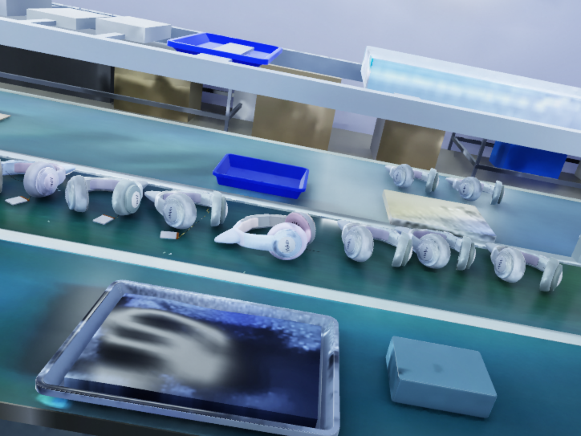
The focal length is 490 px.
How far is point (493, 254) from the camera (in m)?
1.325
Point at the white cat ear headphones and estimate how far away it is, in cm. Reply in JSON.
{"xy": [42, 178], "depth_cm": 119.4}
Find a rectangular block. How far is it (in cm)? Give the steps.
Pixel: (430, 373)
Endpoints: (386, 367), (493, 386)
Size in pixels = √((493 - 386)² + (386 - 367)²) = 109 px
Real size ≈ 17.4 cm
Depth = focal length · real size / size in pixels = 490 · 17.4 / 109 = 78.2 cm
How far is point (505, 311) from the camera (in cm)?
114.4
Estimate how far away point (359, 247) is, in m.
1.183
